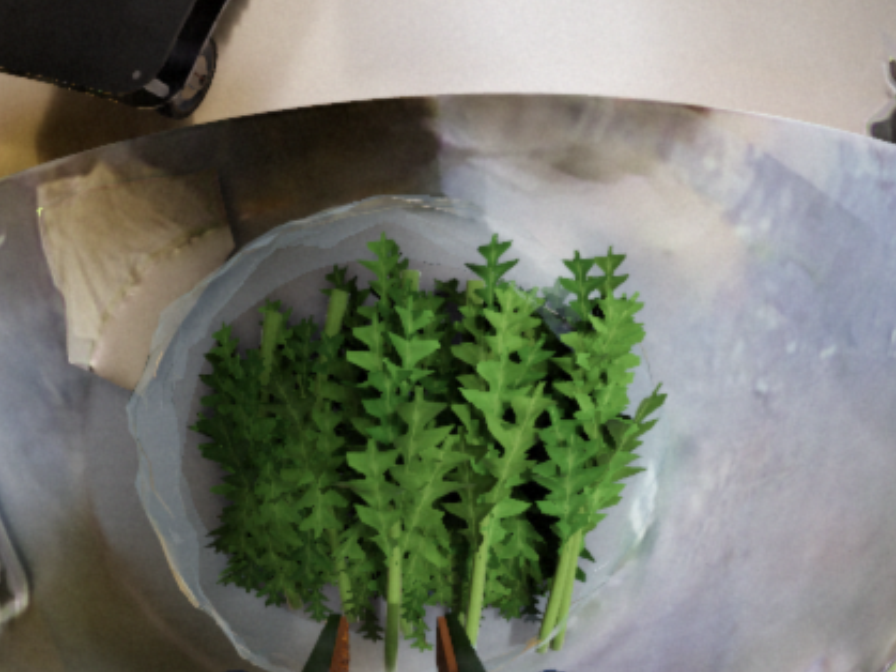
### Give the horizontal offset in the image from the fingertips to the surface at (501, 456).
right by 1.9 inches

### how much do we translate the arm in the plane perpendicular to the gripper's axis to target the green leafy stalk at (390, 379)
left by 0.0 inches; up by 4.0 inches

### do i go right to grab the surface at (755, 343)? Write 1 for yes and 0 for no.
1

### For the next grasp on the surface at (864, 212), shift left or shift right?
right

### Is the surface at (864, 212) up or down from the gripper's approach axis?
up

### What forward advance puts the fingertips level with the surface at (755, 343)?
~2.3 inches

